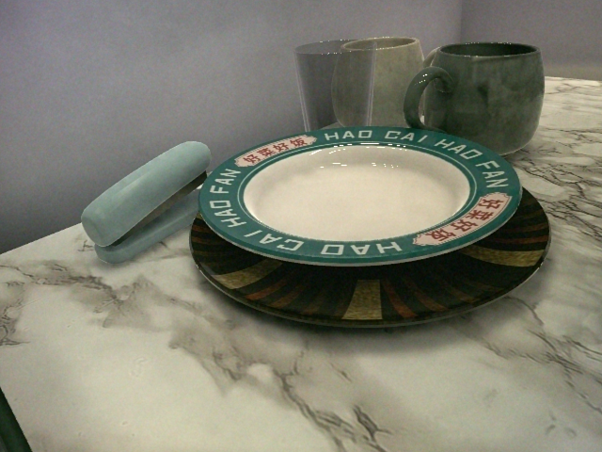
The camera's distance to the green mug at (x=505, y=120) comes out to thirty-seven centimetres.
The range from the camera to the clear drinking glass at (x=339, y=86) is thirty-eight centimetres.
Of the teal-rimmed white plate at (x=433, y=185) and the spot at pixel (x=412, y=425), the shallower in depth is the spot at pixel (x=412, y=425).
